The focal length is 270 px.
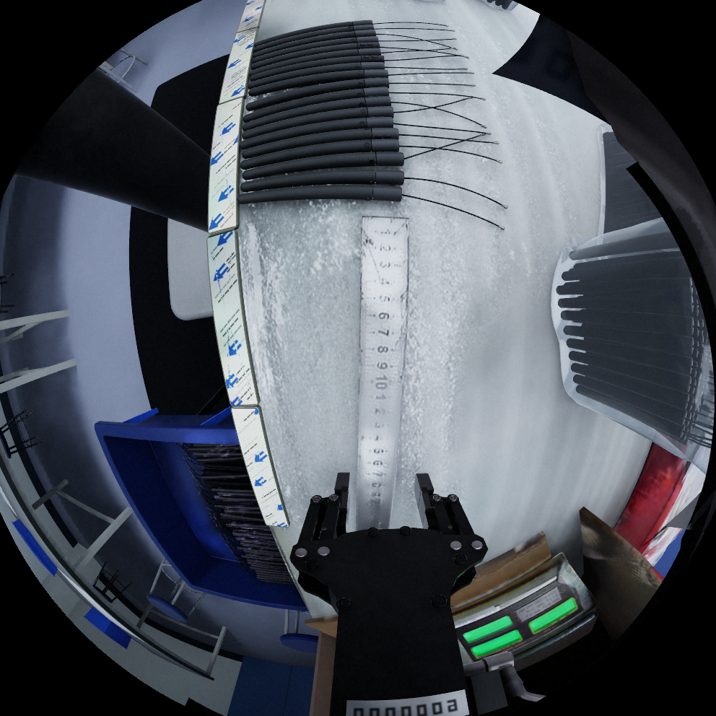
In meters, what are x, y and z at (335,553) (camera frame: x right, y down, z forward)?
(-0.010, 0.087, 0.097)

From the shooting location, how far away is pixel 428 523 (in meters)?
0.12

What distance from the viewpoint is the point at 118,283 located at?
88.2cm

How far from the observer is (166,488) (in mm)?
372

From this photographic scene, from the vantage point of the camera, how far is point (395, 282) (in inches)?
5.97

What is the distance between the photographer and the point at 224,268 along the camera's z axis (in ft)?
0.49

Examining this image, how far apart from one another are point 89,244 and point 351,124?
5.493ft

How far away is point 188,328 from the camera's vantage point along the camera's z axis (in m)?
0.92

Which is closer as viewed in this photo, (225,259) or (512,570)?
(225,259)

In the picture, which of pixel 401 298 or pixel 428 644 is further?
pixel 401 298

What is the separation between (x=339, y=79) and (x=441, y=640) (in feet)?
0.99

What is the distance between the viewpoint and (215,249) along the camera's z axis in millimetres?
145

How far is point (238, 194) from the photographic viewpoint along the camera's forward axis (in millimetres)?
139

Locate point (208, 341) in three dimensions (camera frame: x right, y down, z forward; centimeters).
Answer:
(-58.0, -6.6, 93.2)

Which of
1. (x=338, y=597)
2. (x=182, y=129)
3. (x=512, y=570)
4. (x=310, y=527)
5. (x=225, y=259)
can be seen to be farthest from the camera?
(x=182, y=129)

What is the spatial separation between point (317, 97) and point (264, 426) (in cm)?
23.1

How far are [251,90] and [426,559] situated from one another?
0.994 feet

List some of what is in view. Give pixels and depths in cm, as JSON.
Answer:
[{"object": "thin black rod", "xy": [263, 68], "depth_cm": 10.8}, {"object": "steel ruler", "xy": [380, 359], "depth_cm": 16.2}]
